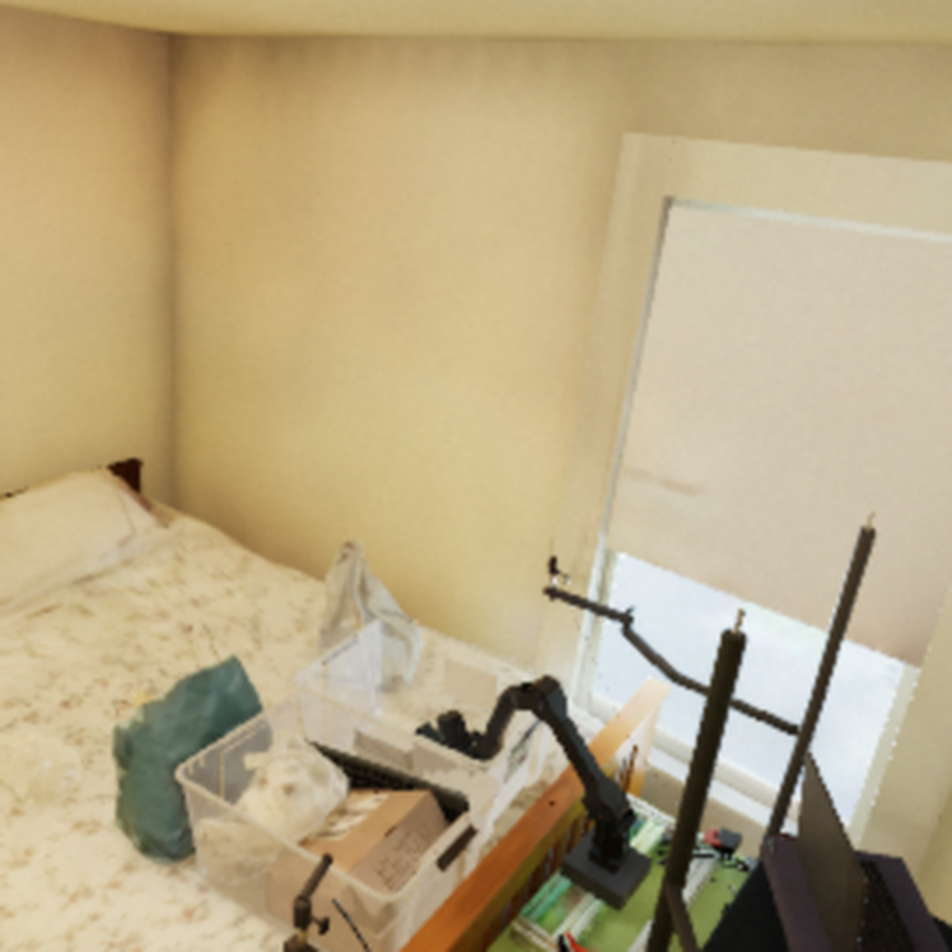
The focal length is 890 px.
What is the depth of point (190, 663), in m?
2.48
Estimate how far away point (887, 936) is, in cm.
154.9
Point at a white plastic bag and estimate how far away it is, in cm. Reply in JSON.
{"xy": [278, 792], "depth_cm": 175.1}
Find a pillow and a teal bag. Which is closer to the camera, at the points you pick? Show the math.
Pillow: at (19, 547), depth ≈ 268.0 cm
Teal bag: at (232, 701), depth ≈ 190.9 cm
Compare the depths: 190.9 < 268.0
Answer: teal bag
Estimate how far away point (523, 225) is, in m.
2.42
